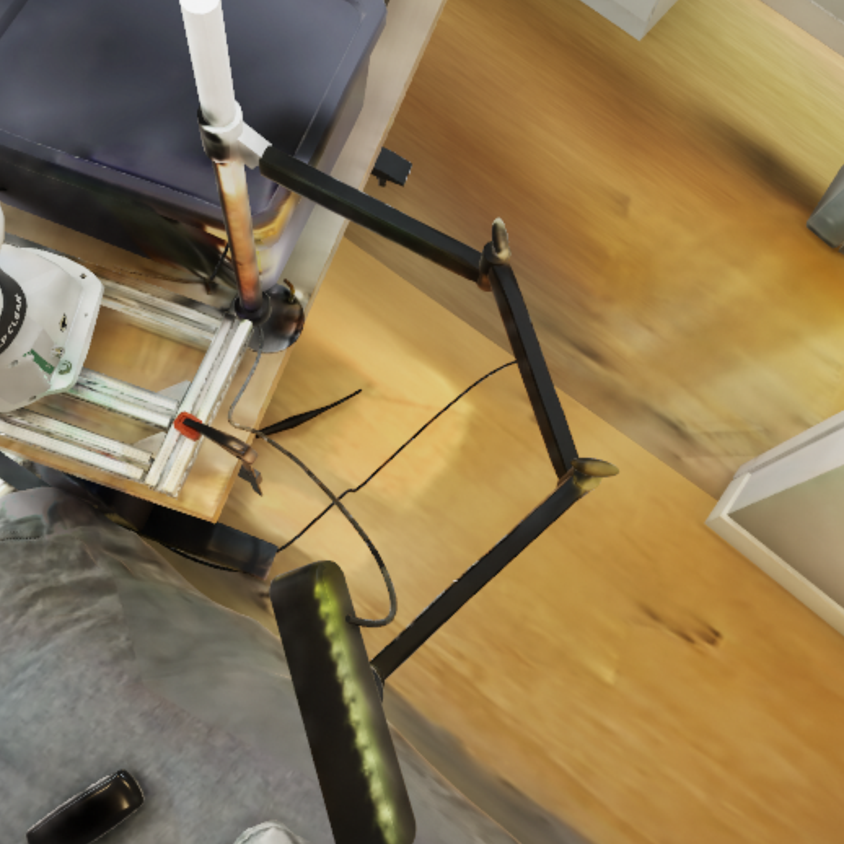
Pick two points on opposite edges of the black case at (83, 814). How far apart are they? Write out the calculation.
Actual size ≈ 6.5 cm
Edges: (71, 797), (98, 837)
Size in pixels = √((98 - 71)² + (837 - 797)²) = 48 px
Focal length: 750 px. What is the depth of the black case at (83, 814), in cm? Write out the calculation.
Depth = focal length × actual size / size in pixels = 750 × 6.5 / 48 = 101.6 cm
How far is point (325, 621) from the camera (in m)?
0.445
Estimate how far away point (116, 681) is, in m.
1.119
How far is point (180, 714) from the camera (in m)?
1.114
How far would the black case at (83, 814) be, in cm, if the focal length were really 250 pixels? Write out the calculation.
Depth = focal length × actual size / size in pixels = 250 × 6.5 / 48 = 33.9 cm
